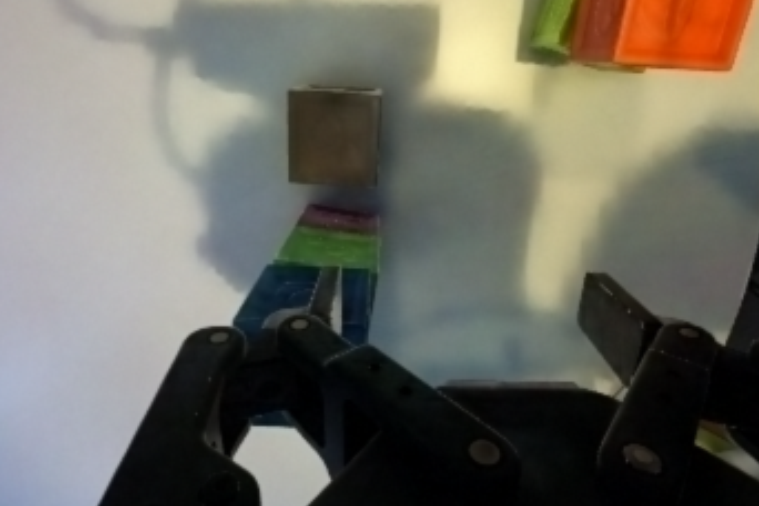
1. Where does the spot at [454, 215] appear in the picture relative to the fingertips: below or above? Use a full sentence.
The spot at [454, 215] appears above the fingertips in the picture.
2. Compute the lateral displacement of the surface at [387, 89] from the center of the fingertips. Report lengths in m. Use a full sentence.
The off-center distance of the surface at [387, 89] from the gripper centerline is 0.025 meters to the left.
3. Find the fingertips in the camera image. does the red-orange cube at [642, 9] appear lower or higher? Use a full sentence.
In the camera image, the red-orange cube at [642, 9] appears higher than the fingertips.
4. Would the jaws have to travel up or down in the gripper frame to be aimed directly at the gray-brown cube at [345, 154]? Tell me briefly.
It's up.
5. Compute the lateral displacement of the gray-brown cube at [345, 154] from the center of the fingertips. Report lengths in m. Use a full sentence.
The off-center distance of the gray-brown cube at [345, 154] from the gripper centerline is 0.051 meters to the left.
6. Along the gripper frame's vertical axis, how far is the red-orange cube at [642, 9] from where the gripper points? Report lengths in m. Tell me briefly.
It's 0.099 meters up in the gripper's frame.
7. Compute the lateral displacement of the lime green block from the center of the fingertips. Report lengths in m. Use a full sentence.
The off-center distance of the lime green block from the gripper centerline is 0.071 meters to the right.
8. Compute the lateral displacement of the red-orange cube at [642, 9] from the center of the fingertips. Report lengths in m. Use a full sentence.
The off-center distance of the red-orange cube at [642, 9] from the gripper centerline is 0.083 meters to the right.
